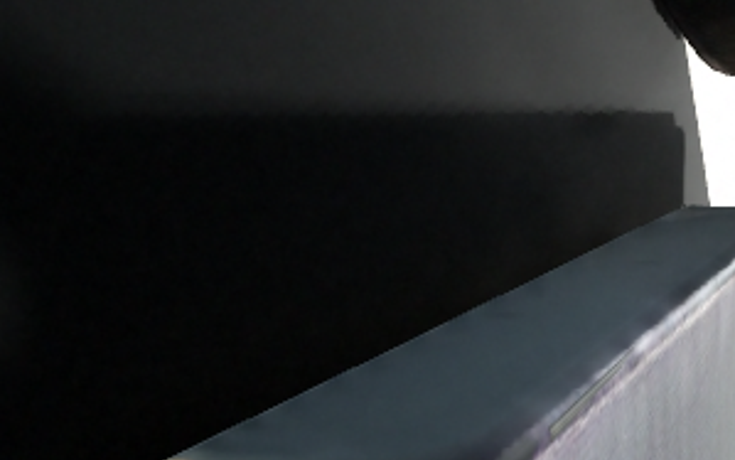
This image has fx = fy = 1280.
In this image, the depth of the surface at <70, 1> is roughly 0.104 m.
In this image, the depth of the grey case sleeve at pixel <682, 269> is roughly 0.186 m.
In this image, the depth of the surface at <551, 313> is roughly 0.154 m.
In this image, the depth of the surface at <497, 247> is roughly 0.189 m.
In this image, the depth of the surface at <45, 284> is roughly 0.102 m.
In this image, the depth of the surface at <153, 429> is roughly 0.115 m.
